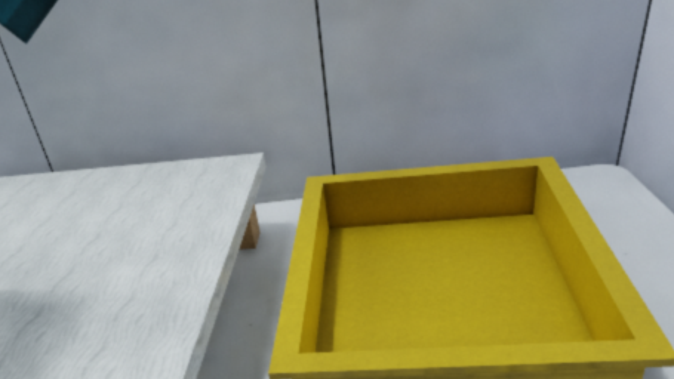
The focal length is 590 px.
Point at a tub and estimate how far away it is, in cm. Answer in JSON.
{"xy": [445, 316], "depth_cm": 59.2}
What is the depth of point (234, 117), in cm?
79.6
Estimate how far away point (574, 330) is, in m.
0.550
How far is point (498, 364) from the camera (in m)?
0.436
